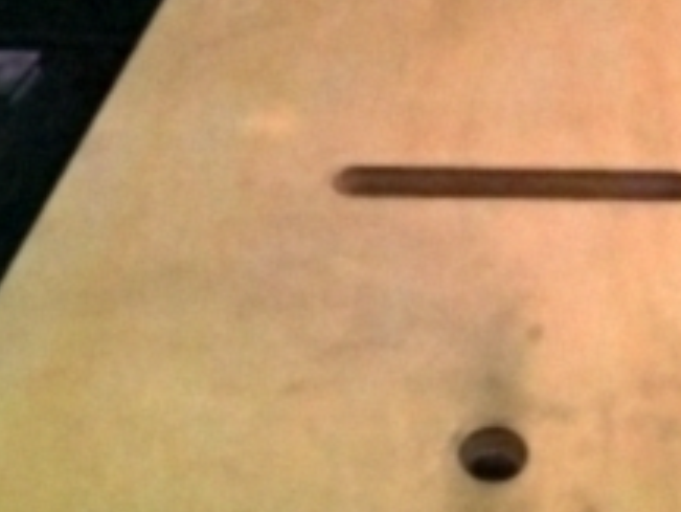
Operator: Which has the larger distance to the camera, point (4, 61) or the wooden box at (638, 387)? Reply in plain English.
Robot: In this photo, of point (4, 61) and the wooden box at (638, 387), the more distant one is point (4, 61).
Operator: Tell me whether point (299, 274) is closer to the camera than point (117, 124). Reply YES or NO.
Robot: YES.
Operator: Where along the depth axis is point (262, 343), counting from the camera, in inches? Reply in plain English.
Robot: The estimated depth of point (262, 343) from the camera is 5.1 in.
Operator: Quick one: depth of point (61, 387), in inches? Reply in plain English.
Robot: The distance between the lens and point (61, 387) is 5.1 in.
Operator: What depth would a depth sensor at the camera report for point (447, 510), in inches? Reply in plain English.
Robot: The depth of point (447, 510) is 4.2 in.
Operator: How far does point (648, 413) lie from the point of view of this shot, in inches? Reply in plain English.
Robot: The distance from the camera to point (648, 413) is 4.4 in.
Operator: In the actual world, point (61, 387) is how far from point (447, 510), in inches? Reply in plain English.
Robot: Point (61, 387) and point (447, 510) are 2.1 in apart.
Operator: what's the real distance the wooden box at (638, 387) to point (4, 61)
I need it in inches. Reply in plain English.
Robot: distance from the wooden box at (638, 387) to point (4, 61) is roughly 12.5 in
